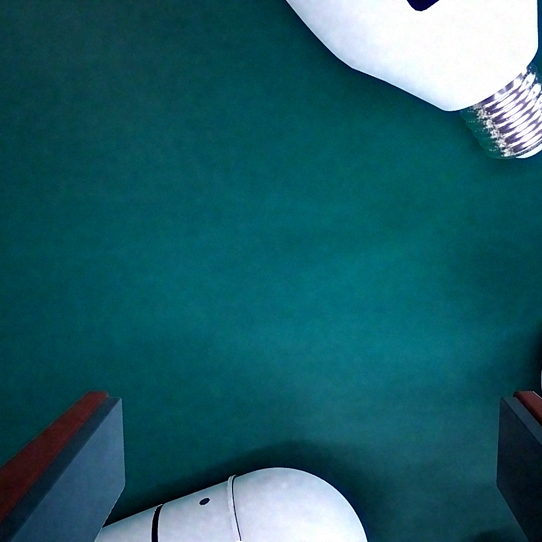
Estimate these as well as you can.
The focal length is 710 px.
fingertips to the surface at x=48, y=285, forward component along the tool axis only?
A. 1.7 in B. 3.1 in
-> B
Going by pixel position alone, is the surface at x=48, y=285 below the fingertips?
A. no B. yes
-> A
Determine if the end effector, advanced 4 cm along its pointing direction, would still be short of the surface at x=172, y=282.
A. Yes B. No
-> A
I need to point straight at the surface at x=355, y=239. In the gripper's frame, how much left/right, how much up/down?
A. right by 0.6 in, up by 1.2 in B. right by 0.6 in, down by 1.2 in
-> A
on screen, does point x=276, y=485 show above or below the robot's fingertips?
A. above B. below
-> B
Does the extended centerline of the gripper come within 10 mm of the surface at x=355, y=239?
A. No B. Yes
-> A
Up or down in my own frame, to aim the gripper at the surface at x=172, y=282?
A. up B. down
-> A
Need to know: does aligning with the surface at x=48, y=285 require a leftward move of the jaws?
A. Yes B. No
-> A
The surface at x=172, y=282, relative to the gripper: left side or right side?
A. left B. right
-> A
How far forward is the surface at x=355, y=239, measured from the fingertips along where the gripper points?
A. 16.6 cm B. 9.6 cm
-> B
